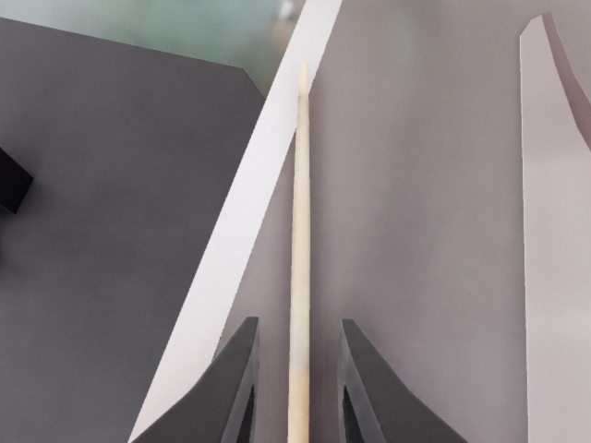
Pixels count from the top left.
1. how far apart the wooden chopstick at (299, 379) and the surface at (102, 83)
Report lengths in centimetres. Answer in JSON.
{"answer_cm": 62.2}
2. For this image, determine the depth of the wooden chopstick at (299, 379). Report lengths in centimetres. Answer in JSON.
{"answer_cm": 11.8}
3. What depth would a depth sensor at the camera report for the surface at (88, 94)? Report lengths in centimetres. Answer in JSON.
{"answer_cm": 62.6}
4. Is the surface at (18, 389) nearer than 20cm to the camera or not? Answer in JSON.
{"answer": false}
